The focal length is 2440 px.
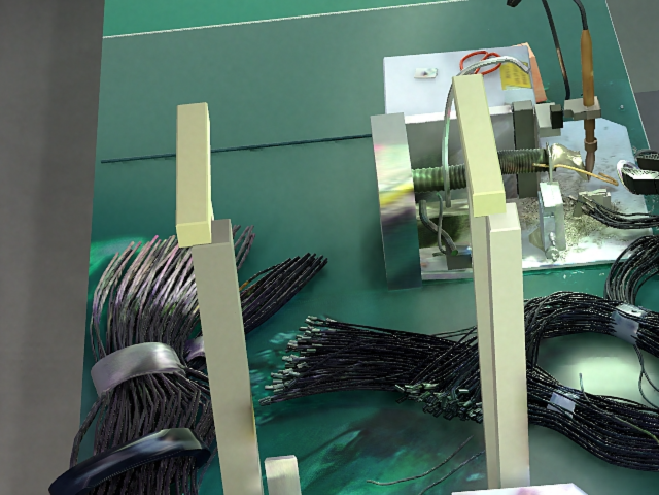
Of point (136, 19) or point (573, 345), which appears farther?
point (136, 19)

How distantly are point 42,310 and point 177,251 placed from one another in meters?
1.33

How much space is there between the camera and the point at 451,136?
377.4cm

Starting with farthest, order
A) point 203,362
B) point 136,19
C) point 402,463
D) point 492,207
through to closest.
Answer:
point 136,19, point 203,362, point 402,463, point 492,207

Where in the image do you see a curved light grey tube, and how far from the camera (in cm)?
(449,99), 363.5 cm

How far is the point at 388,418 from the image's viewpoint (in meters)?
3.44

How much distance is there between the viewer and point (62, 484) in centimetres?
330.0

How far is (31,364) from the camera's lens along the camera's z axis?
16.166ft

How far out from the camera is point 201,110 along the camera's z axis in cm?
287.6

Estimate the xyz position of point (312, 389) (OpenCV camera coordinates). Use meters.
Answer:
(-0.024, 0.201, 3.477)

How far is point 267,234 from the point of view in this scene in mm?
3849

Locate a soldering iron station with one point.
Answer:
(583, 110)

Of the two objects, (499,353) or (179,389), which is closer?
(499,353)

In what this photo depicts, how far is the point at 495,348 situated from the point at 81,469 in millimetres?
773

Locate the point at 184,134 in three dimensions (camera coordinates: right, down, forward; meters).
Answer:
(-0.168, -0.131, 2.836)

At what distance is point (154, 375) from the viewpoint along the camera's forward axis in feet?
11.53

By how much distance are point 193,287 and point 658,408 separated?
0.73 metres

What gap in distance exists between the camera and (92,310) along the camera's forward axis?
3.72m

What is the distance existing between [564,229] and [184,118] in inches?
38.92
